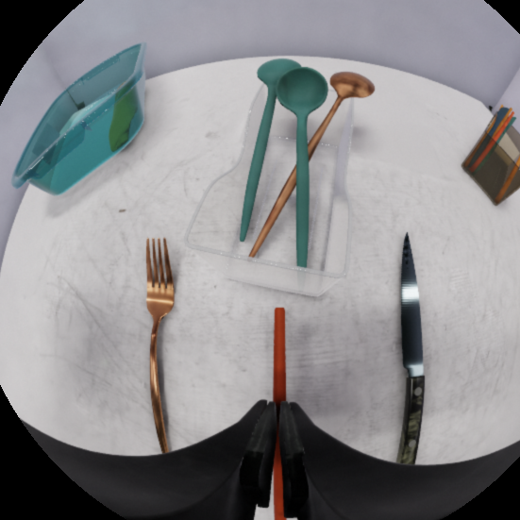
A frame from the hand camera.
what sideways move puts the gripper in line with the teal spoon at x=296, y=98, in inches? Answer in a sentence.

The horizontal offset in the image from the tool tip to the teal spoon at x=296, y=98 is 0.5 inches to the right.

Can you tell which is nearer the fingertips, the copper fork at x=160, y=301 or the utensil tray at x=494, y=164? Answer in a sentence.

Between the copper fork at x=160, y=301 and the utensil tray at x=494, y=164, the end effector is closest to the copper fork.

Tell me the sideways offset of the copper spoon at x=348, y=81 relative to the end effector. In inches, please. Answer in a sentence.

For the fingers to line up with the copper spoon at x=348, y=81, the hand should shift 2.2 inches to the right.

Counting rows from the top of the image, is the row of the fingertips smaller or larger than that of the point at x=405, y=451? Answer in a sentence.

The row number is smaller for the fingertips.

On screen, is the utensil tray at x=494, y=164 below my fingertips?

No.

